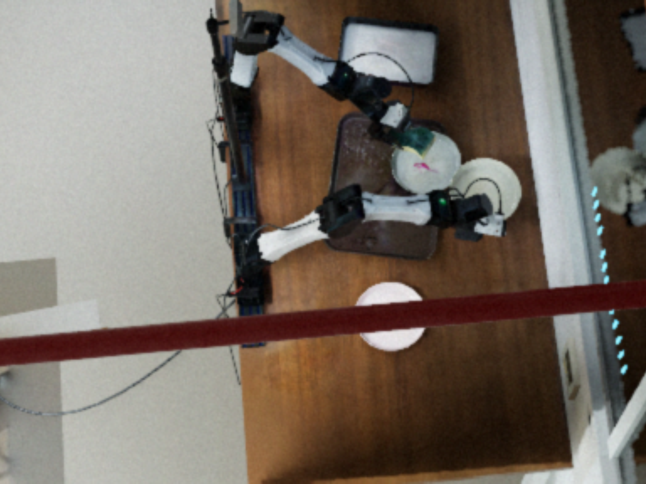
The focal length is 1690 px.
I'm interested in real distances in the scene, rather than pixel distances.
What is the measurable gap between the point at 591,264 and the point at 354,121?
885mm

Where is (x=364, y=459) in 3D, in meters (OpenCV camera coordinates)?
(0.102, 0.539, 4.193)

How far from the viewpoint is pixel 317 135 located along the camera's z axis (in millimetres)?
4529

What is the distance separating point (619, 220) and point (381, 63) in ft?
3.942

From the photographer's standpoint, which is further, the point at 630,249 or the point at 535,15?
the point at 535,15

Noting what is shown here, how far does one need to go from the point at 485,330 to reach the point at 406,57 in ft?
2.632

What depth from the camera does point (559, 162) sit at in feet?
13.446

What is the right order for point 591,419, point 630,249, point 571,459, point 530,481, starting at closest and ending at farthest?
point 630,249 < point 591,419 < point 571,459 < point 530,481

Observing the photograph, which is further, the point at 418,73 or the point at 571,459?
the point at 418,73

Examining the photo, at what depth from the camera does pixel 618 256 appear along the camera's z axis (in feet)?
11.909

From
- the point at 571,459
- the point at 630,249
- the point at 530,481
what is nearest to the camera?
the point at 630,249

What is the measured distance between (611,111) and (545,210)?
0.762m

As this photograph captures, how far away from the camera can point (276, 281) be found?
14.343ft

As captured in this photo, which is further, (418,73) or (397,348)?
(418,73)

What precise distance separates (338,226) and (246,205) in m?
0.453

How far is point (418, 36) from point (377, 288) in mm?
746

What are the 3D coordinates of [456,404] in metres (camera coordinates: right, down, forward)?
(0.336, 0.407, 4.246)

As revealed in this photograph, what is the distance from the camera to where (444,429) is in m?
4.221

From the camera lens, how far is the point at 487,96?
457.1cm

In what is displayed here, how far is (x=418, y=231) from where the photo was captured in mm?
4420

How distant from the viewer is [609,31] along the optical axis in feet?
11.631

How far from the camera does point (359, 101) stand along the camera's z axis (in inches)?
167.55

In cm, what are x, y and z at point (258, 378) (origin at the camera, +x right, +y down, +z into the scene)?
(-16.3, 34.6, 427.3)
